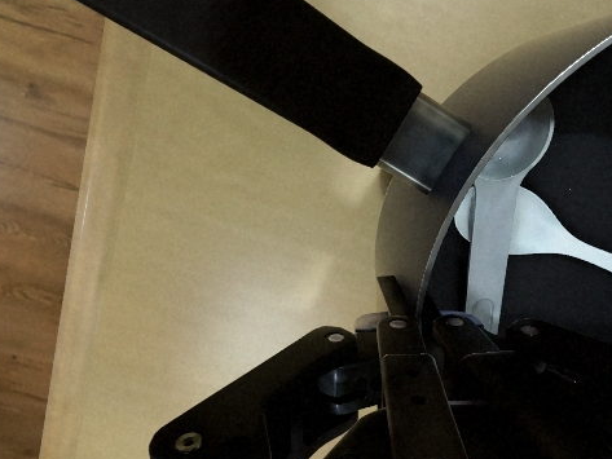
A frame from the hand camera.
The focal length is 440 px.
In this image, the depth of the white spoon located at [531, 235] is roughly 21 cm.
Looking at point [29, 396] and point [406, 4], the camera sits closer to point [406, 4].
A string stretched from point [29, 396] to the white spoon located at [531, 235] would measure 142 cm.
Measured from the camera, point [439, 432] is 7 cm away.
